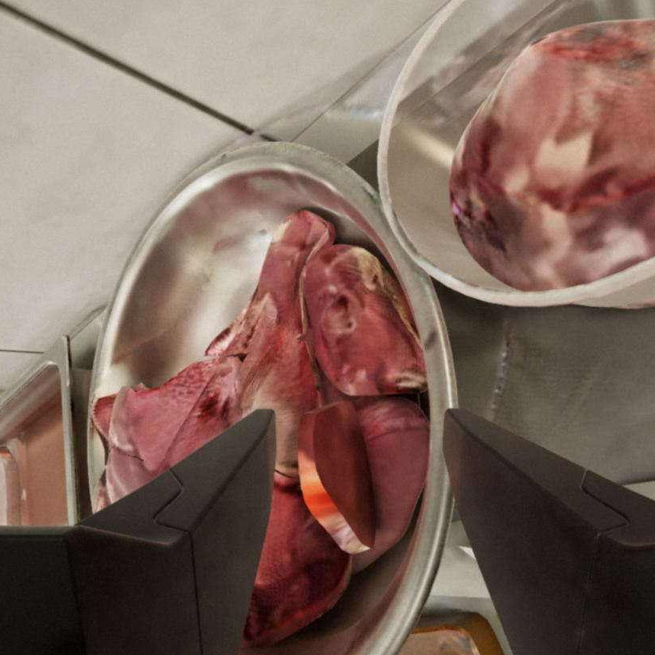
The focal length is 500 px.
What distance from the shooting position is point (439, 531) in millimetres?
203

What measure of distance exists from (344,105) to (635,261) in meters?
0.204

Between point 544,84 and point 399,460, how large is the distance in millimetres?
208

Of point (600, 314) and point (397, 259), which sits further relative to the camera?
point (600, 314)

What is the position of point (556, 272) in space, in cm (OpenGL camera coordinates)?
(10.1, 2.4, -22.3)

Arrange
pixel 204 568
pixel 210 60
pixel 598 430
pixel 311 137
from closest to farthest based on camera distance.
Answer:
pixel 204 568 → pixel 598 430 → pixel 210 60 → pixel 311 137

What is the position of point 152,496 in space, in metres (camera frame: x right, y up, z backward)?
(-0.023, -0.022, -0.066)

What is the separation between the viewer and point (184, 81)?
0.294 metres

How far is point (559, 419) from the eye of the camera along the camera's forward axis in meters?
0.274

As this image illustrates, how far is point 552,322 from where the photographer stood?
280 mm

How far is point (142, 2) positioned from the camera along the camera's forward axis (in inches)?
9.63

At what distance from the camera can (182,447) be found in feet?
1.014

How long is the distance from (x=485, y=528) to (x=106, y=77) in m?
0.304

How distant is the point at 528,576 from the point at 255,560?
0.044 m

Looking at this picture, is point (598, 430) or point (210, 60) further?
point (210, 60)

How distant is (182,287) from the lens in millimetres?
426

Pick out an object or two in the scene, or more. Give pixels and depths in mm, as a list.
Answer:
- raw meat slice [351,508]: 285 mm
- clear plastic tub [427,132]: 248 mm

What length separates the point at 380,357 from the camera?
11.76 inches
